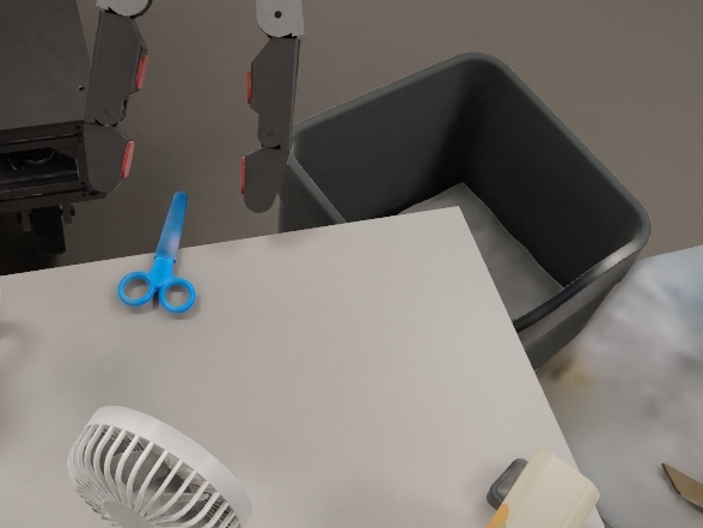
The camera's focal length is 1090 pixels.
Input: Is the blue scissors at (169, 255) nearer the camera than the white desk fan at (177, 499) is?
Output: no
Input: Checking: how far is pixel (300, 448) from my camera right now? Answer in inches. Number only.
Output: 32.3
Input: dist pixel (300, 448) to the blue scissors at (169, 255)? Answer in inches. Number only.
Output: 7.8
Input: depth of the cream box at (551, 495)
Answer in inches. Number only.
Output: 27.5
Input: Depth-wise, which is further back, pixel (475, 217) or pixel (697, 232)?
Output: pixel (697, 232)
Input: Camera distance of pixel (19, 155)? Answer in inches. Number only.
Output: 66.1
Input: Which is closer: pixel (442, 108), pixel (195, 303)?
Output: pixel (195, 303)
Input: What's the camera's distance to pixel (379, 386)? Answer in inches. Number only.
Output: 33.9
